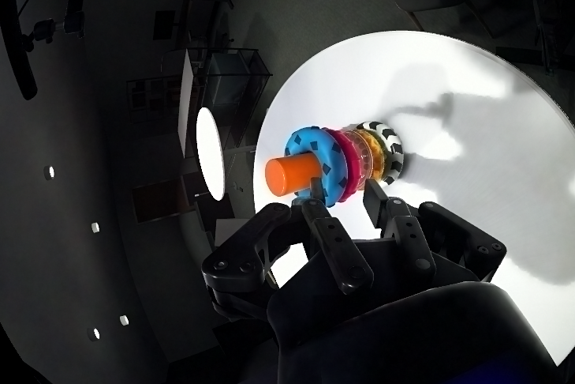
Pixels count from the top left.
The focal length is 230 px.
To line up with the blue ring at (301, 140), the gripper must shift left.
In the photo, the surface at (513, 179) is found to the right of the gripper.
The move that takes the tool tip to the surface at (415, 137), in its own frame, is 0.130 metres to the right, 0.009 metres up and 0.139 metres forward.
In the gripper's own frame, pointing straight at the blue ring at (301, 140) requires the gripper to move up.
